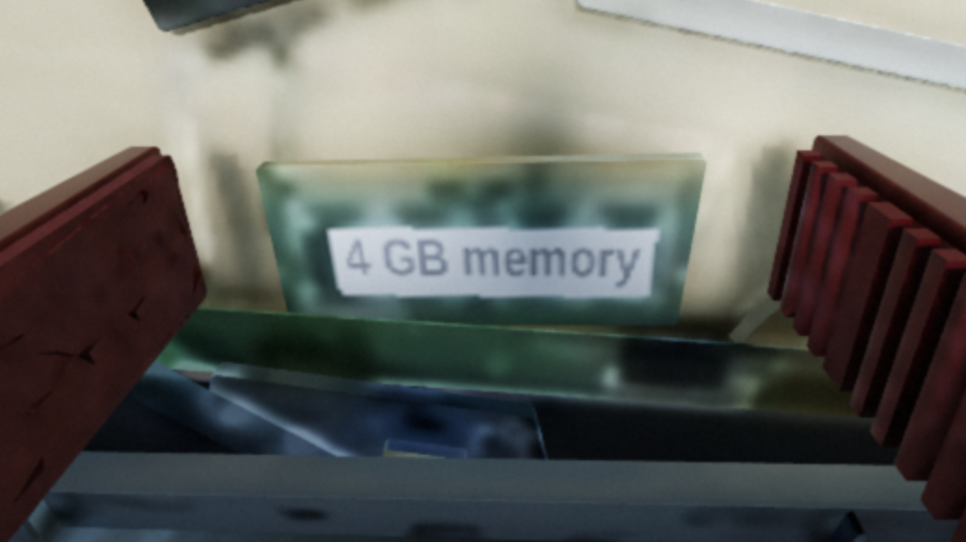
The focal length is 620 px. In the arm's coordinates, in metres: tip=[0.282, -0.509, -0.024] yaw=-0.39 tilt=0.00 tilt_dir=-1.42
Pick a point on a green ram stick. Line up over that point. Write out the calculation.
Green ram stick: at (534, 210)
Spot straight below the gripper: (484, 184)
Error right in the image ≈ 0.007 m
Error up in the image ≈ -0.005 m
Image right, in the arm's axes = (cos(yaw), sin(yaw)) = (cos(-0.39), sin(-0.39)) = (0.925, -0.380)
Image up, in the arm's axes = (-sin(yaw), cos(yaw)) = (0.380, 0.925)
Move = error right × image right + error up × image up = 0.007 × (0.925, -0.380) + (-0.005) × (0.380, 0.925) = (0.005, -0.007) m
Goal = tip + move = (0.282, -0.509) + (0.005, -0.007) = (0.287, -0.516) m
Distance to move = √(0.005² + (-0.007)²) = 0.009 m
Already lined up (within 0.02 m)? 0.009 < 0.02, so yes
